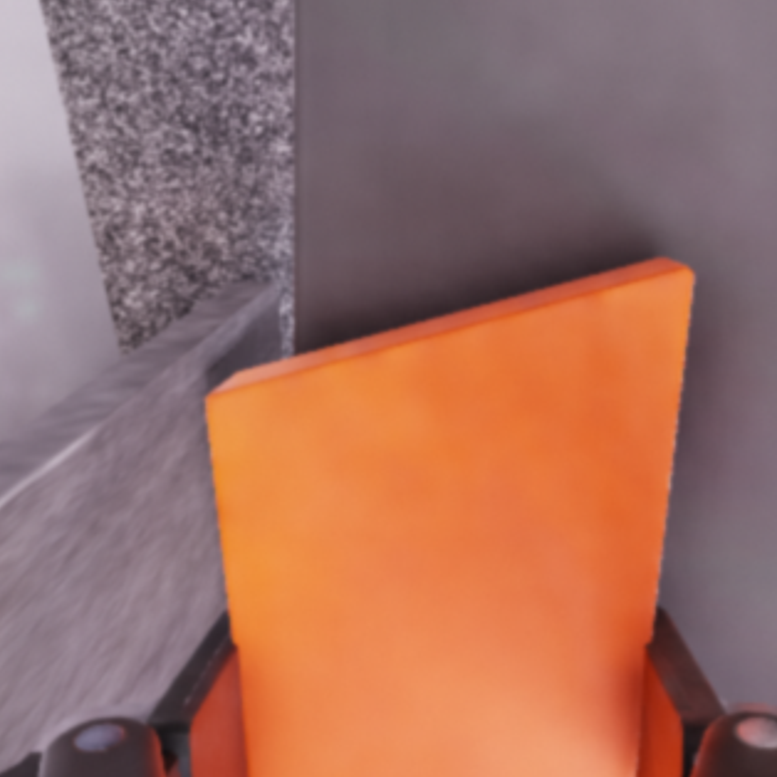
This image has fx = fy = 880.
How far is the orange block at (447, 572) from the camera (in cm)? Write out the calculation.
Real span ≈ 6.0 cm
Edge pixels: (227, 598), (662, 548)
Span in the image = √((662 − 227)² + (598 − 548)²) = 438 px
Depth = focal length × real span ÷ span in the image = 880 × 6.0 ÷ 438 = 12.1 cm
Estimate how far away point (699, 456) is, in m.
0.14
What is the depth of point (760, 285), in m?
0.13
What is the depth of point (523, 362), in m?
0.12
